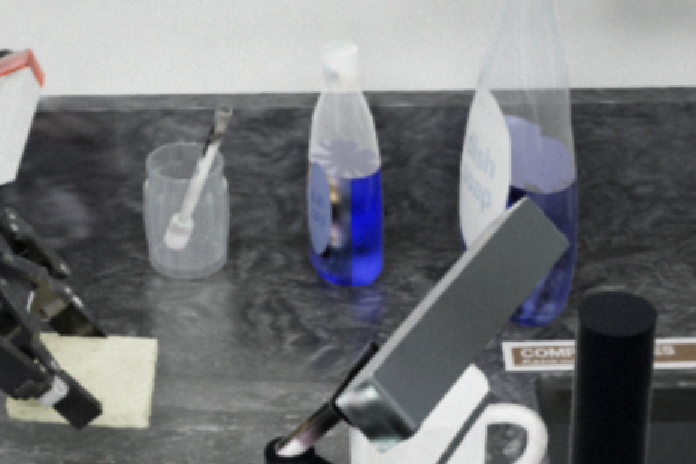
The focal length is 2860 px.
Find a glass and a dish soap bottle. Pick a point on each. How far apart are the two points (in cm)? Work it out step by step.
Glass: pixel (182, 221), depth ≈ 190.5 cm
Dish soap bottle: pixel (347, 140), depth ≈ 186.3 cm
Offset across the image ≈ 11.9 cm
Depth offset = 190.5 − 186.3 = 4.2 cm
Total distance = √(offset across the image² + depth offset²) = √(11.9² + 4.2²) = 12.6 cm
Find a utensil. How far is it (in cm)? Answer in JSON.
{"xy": [199, 172], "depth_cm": 189.3}
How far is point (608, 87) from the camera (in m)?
1.93
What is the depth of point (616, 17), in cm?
190.5
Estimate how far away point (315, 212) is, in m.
1.90
